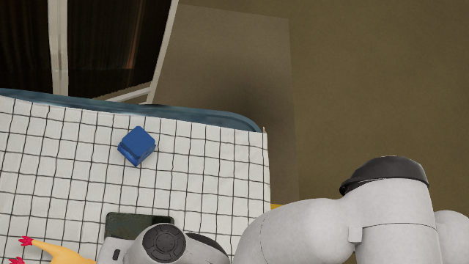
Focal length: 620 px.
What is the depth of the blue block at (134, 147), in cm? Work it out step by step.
True size ≈ 8.0 cm
Endpoints: (125, 157), (148, 134)
Size in pixels = √((148 − 125)² + (157 − 134)²) = 33 px
Depth = focal length × true size ÷ size in pixels = 620 × 8.0 ÷ 33 = 150.3 cm
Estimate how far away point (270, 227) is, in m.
0.87
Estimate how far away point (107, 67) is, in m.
1.93
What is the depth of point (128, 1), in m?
1.66
